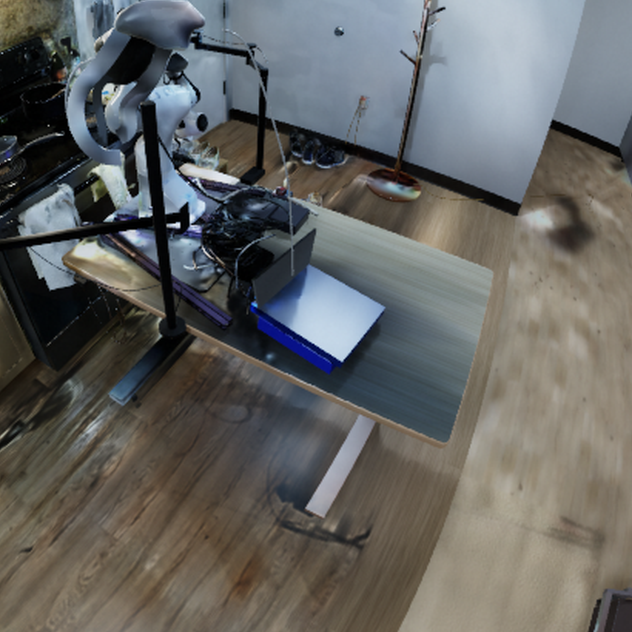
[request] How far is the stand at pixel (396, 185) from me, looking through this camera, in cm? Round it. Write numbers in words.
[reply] three hundred thirteen centimetres
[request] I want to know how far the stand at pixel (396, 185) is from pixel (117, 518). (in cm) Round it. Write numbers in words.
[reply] two hundred sixty centimetres
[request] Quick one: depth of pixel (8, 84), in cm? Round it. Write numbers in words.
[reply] one hundred forty-nine centimetres
